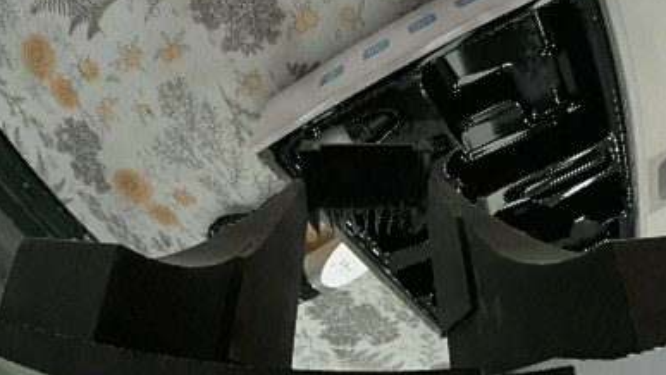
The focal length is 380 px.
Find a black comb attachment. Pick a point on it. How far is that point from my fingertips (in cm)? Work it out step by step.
Where the fingertips would meet: at (365, 173), depth ≈ 14.4 cm
Black comb attachment: at (329, 188), depth ≈ 14.3 cm
Forward = object depth − fingertip depth = 14.3 − 14.4 = -0.1 cm
Right of the fingertips ≈ -1.4 cm
Down from the fingertips ≈ 0.6 cm
Total distance = √(forward² + right² + down²) = √((-0.1)² + (-1.4)² + 0.6²) = 1.5 cm
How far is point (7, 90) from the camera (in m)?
0.240
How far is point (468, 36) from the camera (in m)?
0.168
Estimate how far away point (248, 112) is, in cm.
26.4
